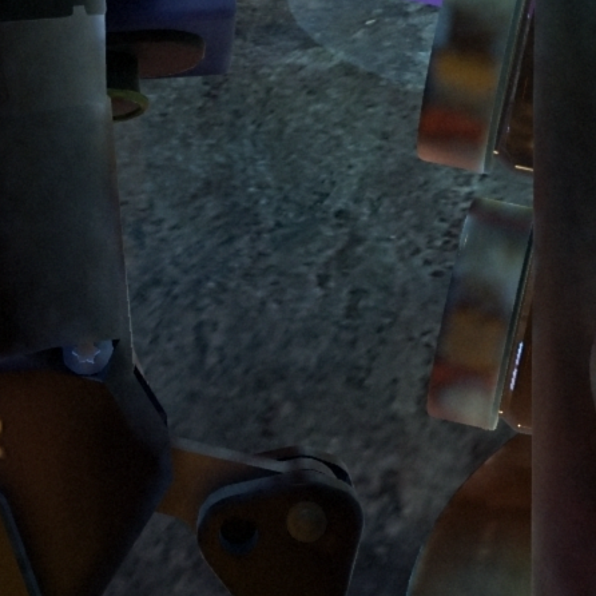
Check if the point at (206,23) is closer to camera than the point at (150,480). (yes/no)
no
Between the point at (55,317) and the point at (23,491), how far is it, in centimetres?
3.0 cm
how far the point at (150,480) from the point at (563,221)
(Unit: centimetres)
7.0 cm
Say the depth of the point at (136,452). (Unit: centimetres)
31.5 cm
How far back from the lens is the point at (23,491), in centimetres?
31.4 cm
